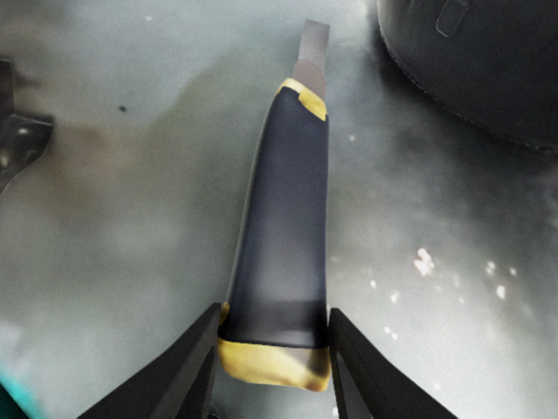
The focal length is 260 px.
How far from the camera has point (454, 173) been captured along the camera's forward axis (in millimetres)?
159

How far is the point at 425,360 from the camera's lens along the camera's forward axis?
4.77 inches

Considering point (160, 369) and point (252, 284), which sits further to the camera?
point (252, 284)

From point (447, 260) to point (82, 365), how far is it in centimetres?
18.8

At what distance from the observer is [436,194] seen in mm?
154

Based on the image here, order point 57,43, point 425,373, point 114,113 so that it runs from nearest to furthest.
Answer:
1. point 425,373
2. point 114,113
3. point 57,43

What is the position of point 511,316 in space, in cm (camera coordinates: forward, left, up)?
(12.8, -10.5, -4.9)

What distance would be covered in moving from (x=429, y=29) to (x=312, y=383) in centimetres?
18.3

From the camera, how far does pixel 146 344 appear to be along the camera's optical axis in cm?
12.4

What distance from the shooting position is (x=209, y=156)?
168mm

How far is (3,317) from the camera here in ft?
0.427

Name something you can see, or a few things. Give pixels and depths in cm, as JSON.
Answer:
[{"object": "knife", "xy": [284, 230], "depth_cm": 10.6}]

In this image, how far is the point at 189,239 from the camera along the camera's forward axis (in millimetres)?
146

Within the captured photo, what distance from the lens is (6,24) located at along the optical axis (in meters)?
0.238

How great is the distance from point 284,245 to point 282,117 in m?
0.060

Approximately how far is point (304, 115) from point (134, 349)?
142 millimetres

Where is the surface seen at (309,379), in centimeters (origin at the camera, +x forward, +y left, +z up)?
(9.8, -1.1, -6.3)

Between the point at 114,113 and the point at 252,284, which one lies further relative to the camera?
the point at 114,113
